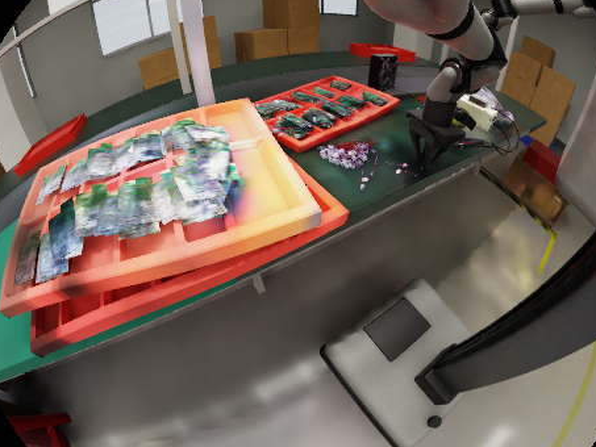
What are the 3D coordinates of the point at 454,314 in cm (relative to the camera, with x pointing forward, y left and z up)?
(72.7, -56.5, -33.2)

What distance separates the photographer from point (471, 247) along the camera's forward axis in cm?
115.6

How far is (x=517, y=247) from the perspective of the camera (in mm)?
1124

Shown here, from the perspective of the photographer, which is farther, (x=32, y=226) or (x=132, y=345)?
(x=132, y=345)

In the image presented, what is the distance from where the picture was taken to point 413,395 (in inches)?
22.20

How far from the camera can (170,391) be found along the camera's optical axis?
743 millimetres

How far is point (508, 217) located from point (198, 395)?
2.085 meters

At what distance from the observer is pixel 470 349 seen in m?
0.395

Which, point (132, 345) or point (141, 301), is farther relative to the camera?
point (132, 345)

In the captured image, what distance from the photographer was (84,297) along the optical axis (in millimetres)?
261

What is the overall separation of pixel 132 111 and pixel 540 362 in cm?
147.2

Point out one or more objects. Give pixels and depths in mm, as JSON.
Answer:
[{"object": "circuit boards", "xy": [205, 205], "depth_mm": 274}, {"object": "red tray", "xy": [355, 91], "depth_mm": 676}]

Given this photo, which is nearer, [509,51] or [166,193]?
[166,193]

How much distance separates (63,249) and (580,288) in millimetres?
673

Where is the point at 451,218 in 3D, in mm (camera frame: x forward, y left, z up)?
(1308, -939, 30)

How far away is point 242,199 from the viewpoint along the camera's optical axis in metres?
0.312

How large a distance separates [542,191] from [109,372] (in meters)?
2.932

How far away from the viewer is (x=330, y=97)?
0.673m
